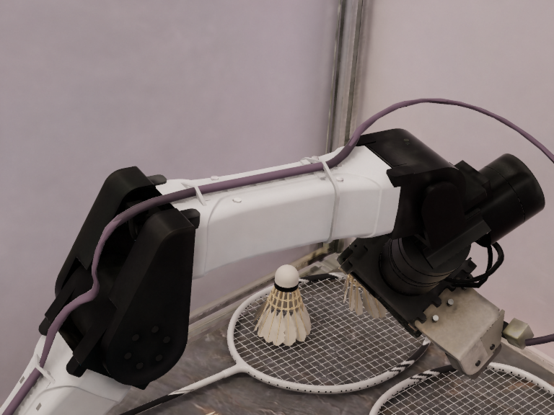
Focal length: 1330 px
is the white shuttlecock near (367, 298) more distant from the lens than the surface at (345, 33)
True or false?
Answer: False
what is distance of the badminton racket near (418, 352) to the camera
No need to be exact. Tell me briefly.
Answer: Somewhere near 1.5 meters.
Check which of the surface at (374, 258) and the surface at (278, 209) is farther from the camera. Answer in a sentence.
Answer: That would be the surface at (374, 258).
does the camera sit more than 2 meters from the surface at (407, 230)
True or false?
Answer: False
